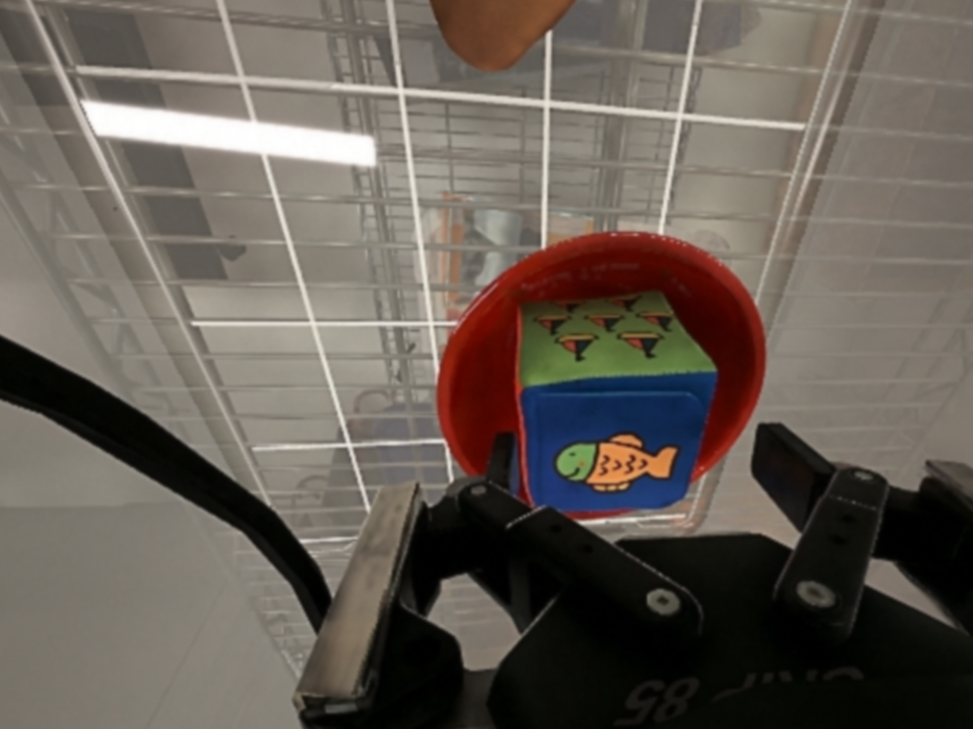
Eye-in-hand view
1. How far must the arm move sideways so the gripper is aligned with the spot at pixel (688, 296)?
right: 0.039 m
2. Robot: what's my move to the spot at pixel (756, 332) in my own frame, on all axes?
right: 0.064 m, up: 0.030 m and forward: 0.044 m
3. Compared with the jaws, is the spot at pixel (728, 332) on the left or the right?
right
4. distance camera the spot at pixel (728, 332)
0.217 m
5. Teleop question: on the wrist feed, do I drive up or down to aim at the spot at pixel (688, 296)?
up
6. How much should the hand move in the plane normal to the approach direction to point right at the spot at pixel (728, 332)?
right: 0.058 m and up: 0.026 m
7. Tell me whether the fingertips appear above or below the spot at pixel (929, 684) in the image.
above
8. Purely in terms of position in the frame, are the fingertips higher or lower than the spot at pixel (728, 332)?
lower
